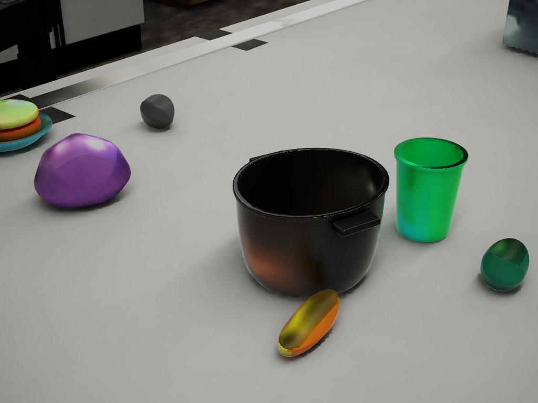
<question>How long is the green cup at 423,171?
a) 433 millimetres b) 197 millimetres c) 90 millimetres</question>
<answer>c</answer>
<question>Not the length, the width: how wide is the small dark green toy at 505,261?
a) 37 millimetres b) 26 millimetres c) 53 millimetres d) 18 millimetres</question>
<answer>a</answer>
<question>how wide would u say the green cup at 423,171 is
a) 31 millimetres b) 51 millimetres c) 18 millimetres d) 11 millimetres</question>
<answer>b</answer>
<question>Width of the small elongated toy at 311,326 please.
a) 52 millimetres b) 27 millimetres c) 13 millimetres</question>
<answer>b</answer>
